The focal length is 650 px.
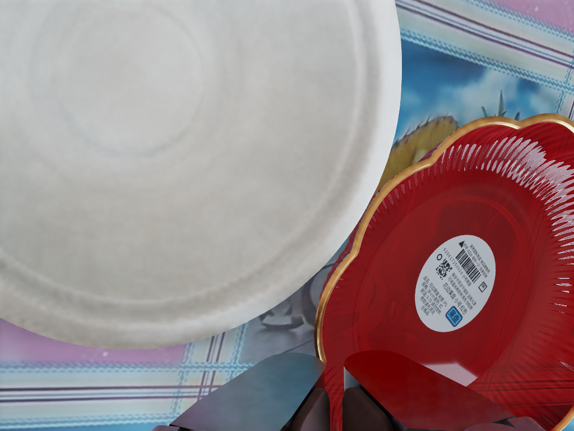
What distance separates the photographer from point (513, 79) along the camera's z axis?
0.264 m

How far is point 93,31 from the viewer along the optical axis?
184mm

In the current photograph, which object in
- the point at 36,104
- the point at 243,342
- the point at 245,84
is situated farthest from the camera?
the point at 243,342

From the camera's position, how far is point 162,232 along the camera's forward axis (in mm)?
197

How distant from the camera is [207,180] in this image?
0.208 m

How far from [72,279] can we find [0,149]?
41 mm

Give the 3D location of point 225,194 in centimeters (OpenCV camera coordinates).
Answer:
(-2.0, -0.7, 20.6)

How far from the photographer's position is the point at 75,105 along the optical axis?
7.38 inches

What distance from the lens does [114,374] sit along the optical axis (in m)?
0.218

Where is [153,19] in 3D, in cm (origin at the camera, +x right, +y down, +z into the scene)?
(-3.9, -5.7, 19.1)

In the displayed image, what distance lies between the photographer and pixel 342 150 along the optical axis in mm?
191

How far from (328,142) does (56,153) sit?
0.080 metres

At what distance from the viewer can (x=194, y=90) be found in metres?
0.203

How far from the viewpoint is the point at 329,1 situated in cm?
18.1

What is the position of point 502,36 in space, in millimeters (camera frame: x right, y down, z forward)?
(85, -70, 255)

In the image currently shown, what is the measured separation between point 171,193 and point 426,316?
0.412ft

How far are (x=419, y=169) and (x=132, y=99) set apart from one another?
9.5cm

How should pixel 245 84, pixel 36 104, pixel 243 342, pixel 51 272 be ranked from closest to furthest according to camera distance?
pixel 51 272, pixel 36 104, pixel 245 84, pixel 243 342

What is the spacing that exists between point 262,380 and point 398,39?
0.105 m

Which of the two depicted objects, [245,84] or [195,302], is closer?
[195,302]

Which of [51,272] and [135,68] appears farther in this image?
[135,68]

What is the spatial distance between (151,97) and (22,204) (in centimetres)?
5.0
